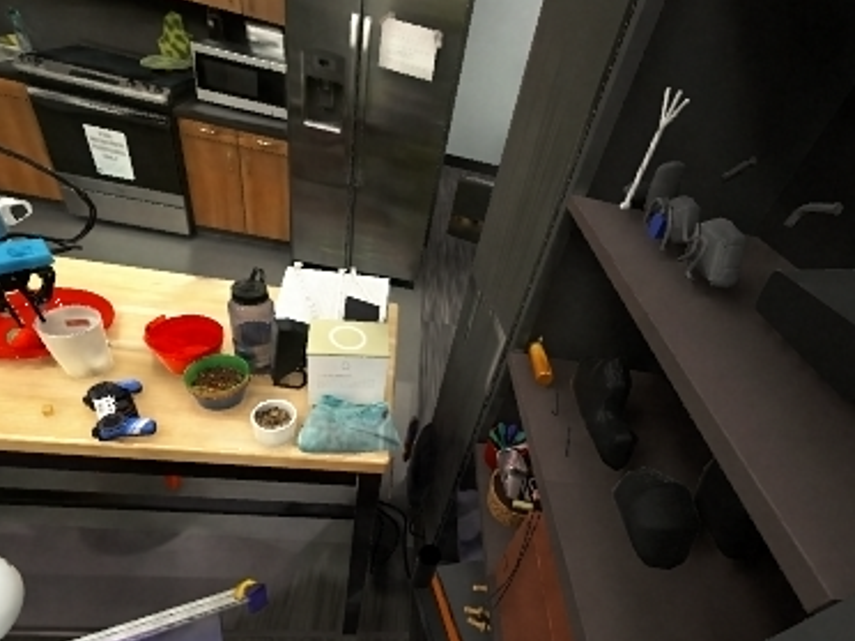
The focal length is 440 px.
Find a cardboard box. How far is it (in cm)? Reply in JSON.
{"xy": [359, 361], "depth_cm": 91.5}
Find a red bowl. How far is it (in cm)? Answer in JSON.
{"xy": [180, 348], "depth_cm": 100.8}
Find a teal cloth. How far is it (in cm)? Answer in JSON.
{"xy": [357, 430], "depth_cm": 91.6}
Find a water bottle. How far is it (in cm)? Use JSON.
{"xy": [247, 336], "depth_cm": 92.6}
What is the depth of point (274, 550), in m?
1.719
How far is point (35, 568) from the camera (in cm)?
149.4
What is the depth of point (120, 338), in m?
0.999
